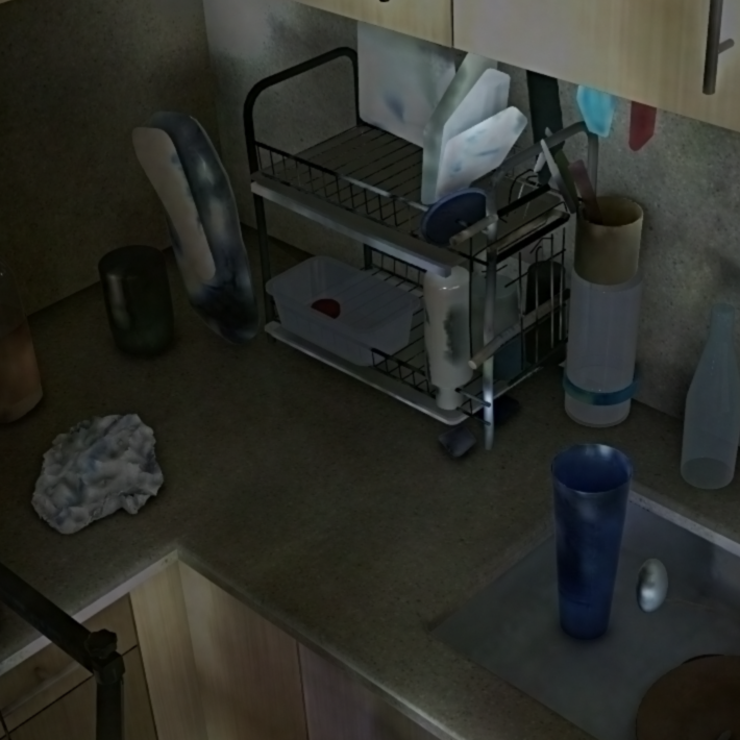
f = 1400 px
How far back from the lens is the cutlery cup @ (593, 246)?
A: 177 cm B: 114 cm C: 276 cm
A
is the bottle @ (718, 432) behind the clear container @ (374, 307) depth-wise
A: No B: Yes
A
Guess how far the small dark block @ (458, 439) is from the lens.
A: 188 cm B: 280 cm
A
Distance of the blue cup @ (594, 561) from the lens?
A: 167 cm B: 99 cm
A
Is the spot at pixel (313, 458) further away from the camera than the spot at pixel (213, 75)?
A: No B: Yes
A
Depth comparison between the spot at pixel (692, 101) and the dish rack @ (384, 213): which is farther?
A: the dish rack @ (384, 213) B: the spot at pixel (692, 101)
A
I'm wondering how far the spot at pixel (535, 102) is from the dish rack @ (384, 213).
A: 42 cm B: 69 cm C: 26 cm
C
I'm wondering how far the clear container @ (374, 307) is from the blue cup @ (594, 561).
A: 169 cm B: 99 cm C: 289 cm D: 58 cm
D
